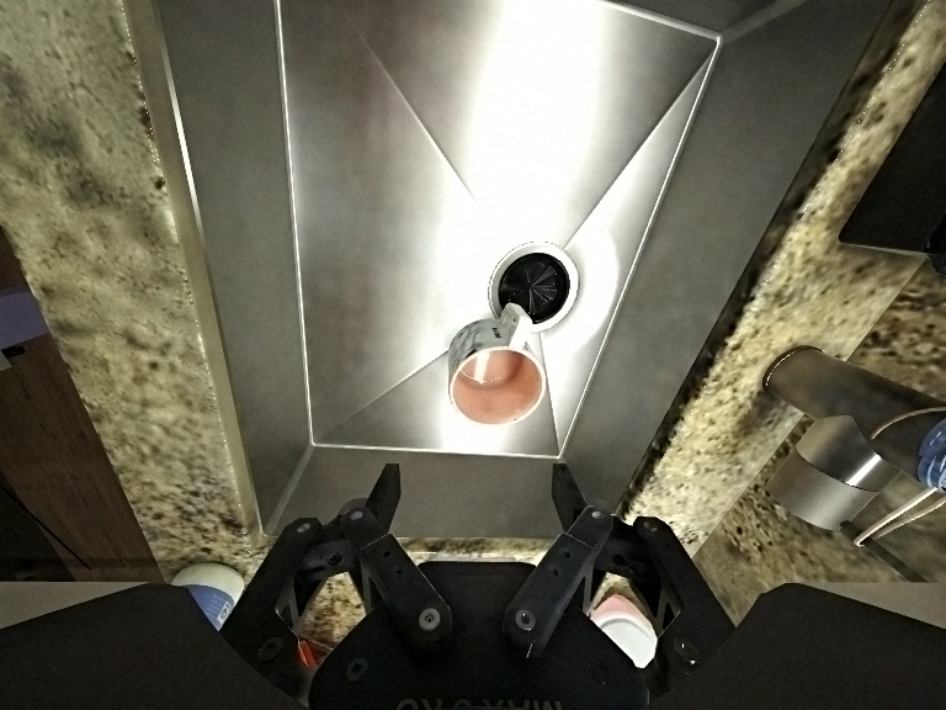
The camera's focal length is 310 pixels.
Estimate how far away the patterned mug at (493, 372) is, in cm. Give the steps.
Actual size: about 12.5 cm
Opposite edges: (481, 319), (506, 424)
Size in the image = sqrt((506 - 481)^2 + (424 - 319)^2) = 108 px
Depth = focal length * actual size / size in the image = 310 * 12.5 / 108 = 35.9 cm
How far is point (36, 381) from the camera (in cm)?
109.3
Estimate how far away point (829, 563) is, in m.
0.268
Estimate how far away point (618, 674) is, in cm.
7.7
